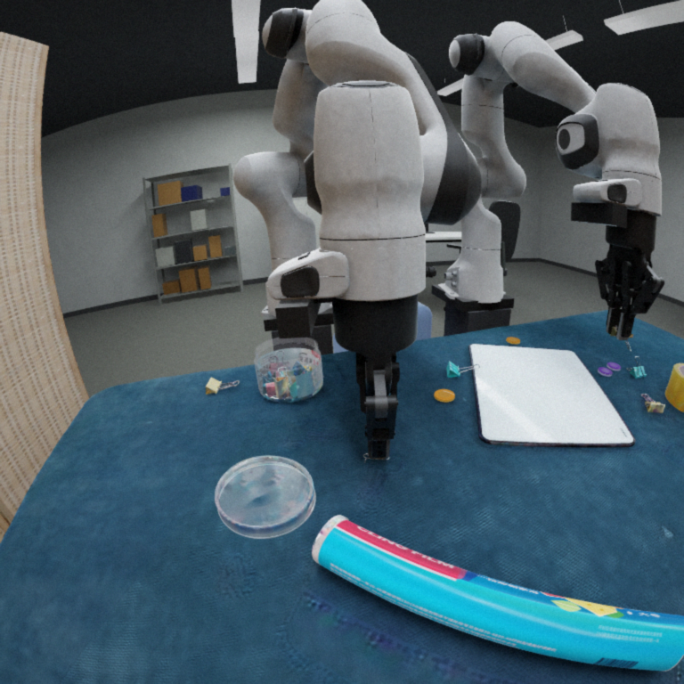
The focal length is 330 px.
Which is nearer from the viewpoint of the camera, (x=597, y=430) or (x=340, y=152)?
(x=340, y=152)

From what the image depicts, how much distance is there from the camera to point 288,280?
0.830 ft

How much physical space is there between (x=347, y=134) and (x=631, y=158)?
355mm

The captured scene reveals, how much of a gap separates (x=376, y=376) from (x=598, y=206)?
333 mm

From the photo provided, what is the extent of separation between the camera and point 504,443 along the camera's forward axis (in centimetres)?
35.2

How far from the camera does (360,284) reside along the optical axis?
0.796ft

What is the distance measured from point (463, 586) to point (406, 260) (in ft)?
0.76

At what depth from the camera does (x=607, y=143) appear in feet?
0.90

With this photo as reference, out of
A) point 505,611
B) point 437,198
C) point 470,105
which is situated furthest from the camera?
point 470,105

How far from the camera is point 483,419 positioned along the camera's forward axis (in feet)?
1.30

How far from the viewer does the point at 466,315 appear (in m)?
0.84

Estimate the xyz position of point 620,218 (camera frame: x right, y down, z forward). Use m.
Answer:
(0.314, -0.139, 0.268)

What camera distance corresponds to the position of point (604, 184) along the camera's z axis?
269 millimetres

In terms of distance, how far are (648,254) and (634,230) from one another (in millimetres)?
37

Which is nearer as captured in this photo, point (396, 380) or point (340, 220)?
point (340, 220)

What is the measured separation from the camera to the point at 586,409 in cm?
38.6

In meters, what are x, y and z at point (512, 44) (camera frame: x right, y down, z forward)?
(0.308, -0.536, 0.377)
